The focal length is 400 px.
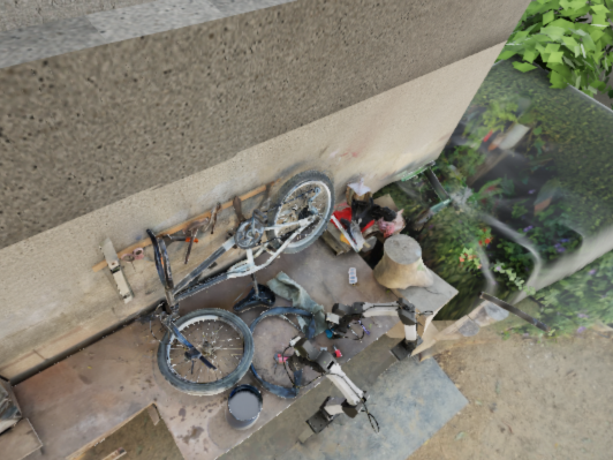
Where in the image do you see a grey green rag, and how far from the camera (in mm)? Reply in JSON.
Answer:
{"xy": [292, 289], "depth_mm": 2385}

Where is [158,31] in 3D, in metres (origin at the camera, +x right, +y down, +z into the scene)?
(-0.418, -0.560, 1.115)

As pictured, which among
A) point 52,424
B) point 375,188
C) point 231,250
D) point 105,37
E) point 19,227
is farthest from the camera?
point 375,188

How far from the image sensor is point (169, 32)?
1.136 m

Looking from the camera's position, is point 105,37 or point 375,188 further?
point 375,188

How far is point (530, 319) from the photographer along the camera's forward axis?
9.164 feet

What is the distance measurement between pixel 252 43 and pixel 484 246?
8.472 ft

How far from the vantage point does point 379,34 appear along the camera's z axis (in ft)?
5.897

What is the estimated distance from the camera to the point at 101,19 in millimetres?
1105

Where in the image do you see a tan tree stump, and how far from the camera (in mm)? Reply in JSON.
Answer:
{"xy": [402, 263], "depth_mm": 2266}

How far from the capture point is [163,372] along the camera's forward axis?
190.0 centimetres

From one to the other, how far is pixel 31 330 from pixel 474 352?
2.881 m

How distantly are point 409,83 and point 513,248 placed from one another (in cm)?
165.0

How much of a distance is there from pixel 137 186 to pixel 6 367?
111.6 centimetres

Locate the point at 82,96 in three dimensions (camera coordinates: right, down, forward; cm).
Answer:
(-63.1, -37.7, 109.9)

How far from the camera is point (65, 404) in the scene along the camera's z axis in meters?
1.832

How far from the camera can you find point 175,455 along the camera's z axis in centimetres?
240.9

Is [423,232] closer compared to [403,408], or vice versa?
[403,408]

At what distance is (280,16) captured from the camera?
1360 millimetres
